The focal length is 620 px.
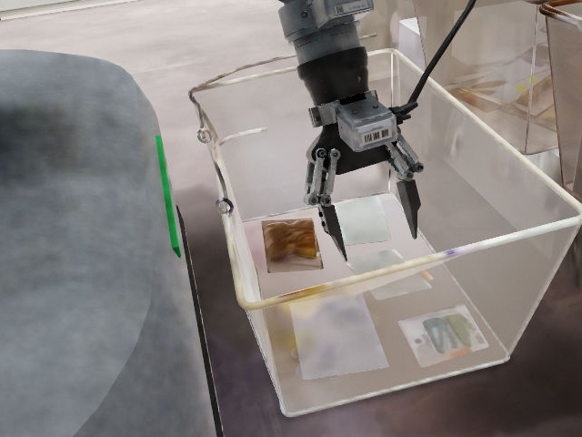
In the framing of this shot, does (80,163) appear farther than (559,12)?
No

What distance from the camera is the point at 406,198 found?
61.5cm

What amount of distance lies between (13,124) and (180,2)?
4.725ft

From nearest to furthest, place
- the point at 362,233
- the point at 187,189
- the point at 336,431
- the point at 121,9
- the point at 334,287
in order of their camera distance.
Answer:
1. the point at 334,287
2. the point at 336,431
3. the point at 362,233
4. the point at 187,189
5. the point at 121,9

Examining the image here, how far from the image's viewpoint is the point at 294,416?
51.4cm

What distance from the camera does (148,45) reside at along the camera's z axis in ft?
4.639

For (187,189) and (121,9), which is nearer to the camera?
(187,189)

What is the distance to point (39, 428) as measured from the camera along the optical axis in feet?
0.726

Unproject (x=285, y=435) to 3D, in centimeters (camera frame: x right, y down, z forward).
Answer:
(-0.5, 17.6, 50.1)

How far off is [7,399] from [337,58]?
423 mm

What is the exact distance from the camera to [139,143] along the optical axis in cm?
42.1

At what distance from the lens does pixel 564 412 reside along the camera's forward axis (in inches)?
19.65

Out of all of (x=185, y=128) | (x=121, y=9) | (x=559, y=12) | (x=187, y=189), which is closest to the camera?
(x=559, y=12)

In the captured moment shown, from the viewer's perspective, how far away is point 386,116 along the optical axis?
531 mm

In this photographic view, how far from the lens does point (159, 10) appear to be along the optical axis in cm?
167.6

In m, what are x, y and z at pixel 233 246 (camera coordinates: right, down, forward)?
(-0.042, 0.020, 0.444)

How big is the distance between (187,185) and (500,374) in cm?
49.2

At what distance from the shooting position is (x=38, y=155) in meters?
0.371

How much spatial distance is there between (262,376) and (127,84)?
0.280 meters

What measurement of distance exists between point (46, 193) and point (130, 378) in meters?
0.132

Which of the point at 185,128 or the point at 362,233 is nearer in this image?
the point at 362,233

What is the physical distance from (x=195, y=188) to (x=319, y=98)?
1.048 feet

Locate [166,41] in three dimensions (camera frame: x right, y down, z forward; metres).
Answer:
(-0.289, -0.412, 1.432)
